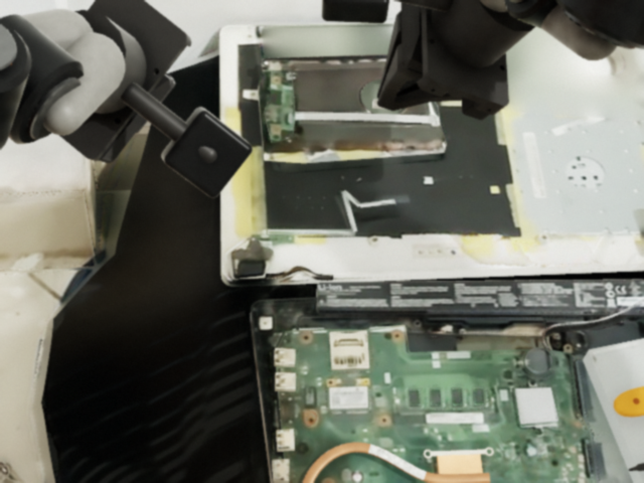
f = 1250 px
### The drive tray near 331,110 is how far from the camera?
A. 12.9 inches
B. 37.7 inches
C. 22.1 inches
B.

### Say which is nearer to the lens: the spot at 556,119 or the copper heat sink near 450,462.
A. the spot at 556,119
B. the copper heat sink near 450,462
B.

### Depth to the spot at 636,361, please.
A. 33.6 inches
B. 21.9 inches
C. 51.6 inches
A.

